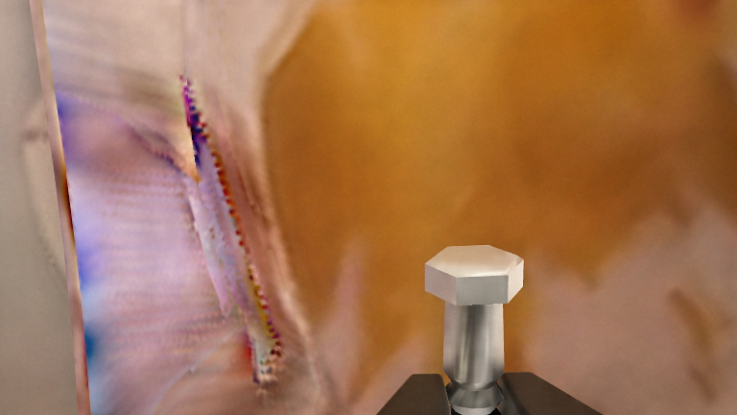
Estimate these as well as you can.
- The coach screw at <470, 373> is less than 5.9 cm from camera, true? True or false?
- False.
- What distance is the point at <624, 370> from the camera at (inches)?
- Approx. 6 in.
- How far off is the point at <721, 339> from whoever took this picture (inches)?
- Approx. 6 in.
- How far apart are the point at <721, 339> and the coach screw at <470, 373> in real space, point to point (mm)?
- Approx. 79 mm.
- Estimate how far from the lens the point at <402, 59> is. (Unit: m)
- Approx. 0.14 m.
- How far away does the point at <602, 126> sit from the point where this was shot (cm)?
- Approx. 14 cm.
